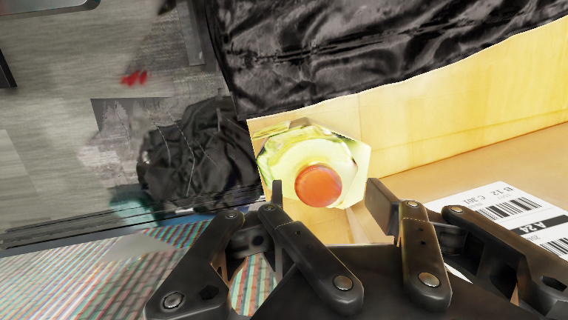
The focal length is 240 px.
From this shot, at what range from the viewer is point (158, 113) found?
45.50 inches

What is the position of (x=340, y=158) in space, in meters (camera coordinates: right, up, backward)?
(0.052, 0.002, -0.222)

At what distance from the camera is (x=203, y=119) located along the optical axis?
3.802 feet

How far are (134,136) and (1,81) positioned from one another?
1.963ft

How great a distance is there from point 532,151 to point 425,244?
0.285 meters

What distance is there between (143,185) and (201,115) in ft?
1.674

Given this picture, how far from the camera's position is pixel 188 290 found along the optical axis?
73mm

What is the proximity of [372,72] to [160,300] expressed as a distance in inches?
11.05

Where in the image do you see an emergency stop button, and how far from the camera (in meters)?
(310, 167), 0.200 meters

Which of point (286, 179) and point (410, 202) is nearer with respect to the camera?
point (410, 202)

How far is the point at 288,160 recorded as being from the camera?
0.728 ft

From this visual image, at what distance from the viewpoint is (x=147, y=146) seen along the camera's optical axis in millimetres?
1193

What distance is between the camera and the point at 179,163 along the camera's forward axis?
1.223m

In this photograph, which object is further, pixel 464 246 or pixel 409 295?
pixel 464 246

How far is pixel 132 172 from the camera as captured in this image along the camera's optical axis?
1.245 meters

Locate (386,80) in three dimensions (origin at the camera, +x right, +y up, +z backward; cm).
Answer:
(11.7, 9.1, -27.4)

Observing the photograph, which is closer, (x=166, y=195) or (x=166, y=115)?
(x=166, y=115)

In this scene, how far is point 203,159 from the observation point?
123.5cm
